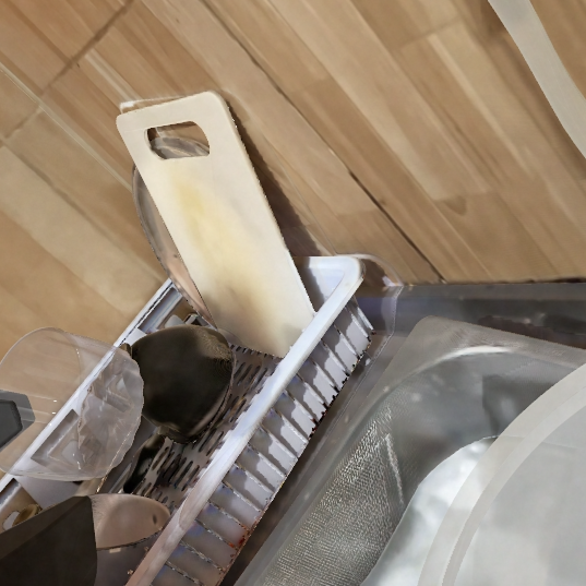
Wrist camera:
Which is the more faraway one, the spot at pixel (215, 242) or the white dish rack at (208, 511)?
The spot at pixel (215, 242).
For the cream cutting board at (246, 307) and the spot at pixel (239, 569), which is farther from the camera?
The cream cutting board at (246, 307).
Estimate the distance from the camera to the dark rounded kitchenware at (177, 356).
71.0 cm.
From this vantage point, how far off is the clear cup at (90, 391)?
34.4 cm.
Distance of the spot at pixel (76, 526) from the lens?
10.3 cm.
